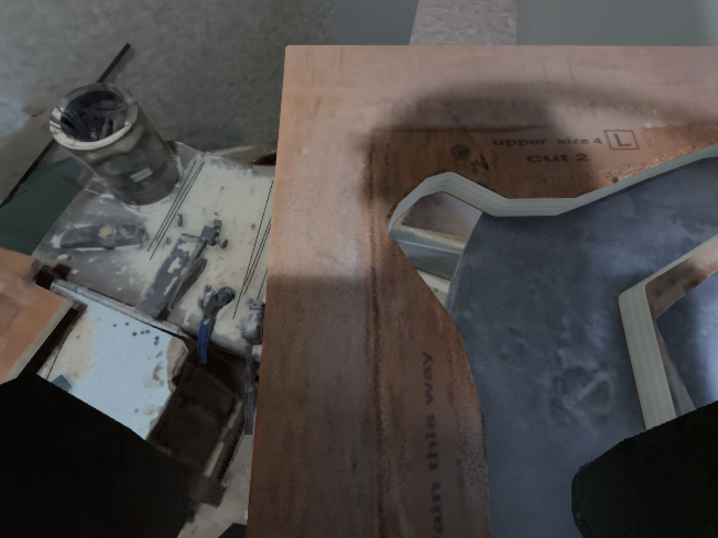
[request] Need the vertical delta between the gripper's pointing axis and the wooden frame panel at x=358, y=352 in gripper coordinates.
[reply] 2.0cm up
[request] Exercise: find the lateral displacement from the fingertips to the wooden frame panel at x=358, y=352.
[reply] 0.4cm left
[request] Suppose you drive the end effector forward by 4cm. Would you still come up short of the wooden frame panel at x=358, y=352? Write 1 for yes and 0 for no.
[reply] 0
[request] The spot at pixel x=332, y=185 on the left side of the tool? Write 1 for yes and 0 for no.
[reply] 1
[request] Could you tell me how far to the left or right the spot at pixel x=634, y=346 is from the fingers?
[reply] 7.7cm right
[request] distance gripper fingertips→the spot at pixel x=373, y=147?
[reply] ~9.1cm
